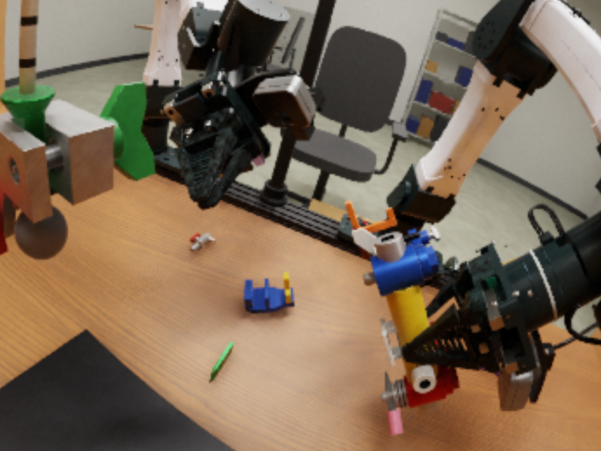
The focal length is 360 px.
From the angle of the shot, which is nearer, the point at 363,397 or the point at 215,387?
the point at 215,387

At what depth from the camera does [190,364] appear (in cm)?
34.4

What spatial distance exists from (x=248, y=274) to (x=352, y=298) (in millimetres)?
156

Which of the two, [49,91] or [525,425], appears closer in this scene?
[49,91]

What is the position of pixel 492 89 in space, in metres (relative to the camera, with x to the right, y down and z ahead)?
(0.229, -0.155, 0.356)

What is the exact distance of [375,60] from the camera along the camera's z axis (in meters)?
1.794

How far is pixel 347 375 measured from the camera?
393mm

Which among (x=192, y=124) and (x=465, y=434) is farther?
(x=465, y=434)

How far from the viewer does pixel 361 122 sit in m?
1.933

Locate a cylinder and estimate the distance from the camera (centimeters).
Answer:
(399, 267), 24.9 centimeters

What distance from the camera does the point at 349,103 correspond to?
6.268 feet

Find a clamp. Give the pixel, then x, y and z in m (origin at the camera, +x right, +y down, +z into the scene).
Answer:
[84, 134], at (-0.068, -0.029, 0.095)

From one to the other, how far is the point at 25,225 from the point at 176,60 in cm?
53.2

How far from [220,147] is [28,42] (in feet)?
0.649

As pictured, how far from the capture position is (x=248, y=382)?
349mm

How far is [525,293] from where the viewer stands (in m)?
0.212

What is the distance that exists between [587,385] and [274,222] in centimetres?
67.9

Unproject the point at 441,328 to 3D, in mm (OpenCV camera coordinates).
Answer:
(104, 74, 238)

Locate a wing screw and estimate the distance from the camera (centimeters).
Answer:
[126, 105], 12.0 centimeters

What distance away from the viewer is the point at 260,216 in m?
0.617

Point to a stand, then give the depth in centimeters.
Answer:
[30, 448], 19.4 centimeters
